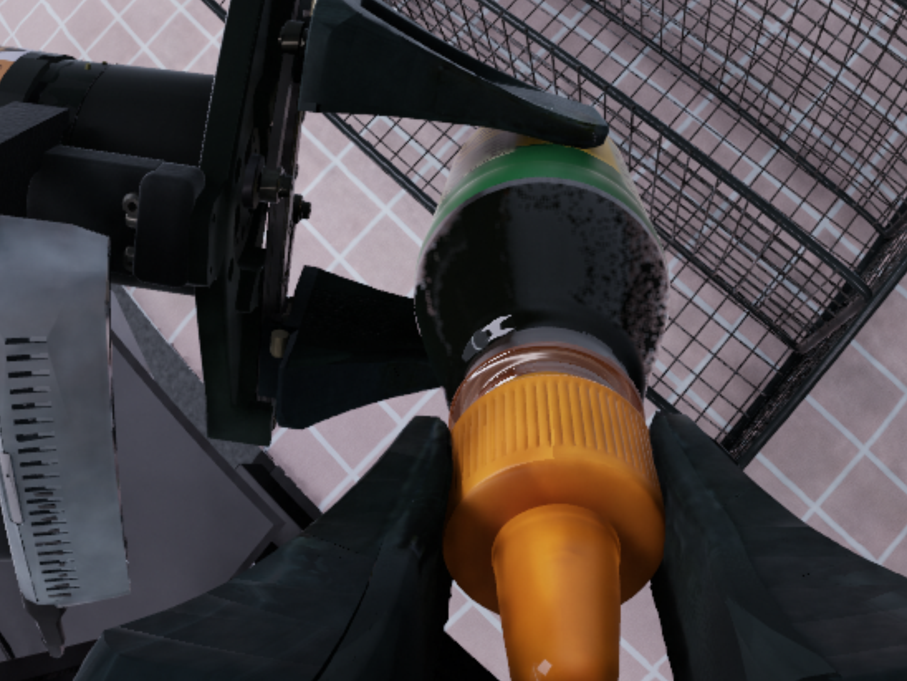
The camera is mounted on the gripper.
Query: Tell me if the black wire rack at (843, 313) is further right than the fingers.
A. No B. Yes
Result: B
Query: If we only count the gripper's forward direction, how far is the black wire rack from the fingertips?
A. 37.5 inches B. 20.2 inches C. 10.9 inches D. 5.9 inches
Result: D
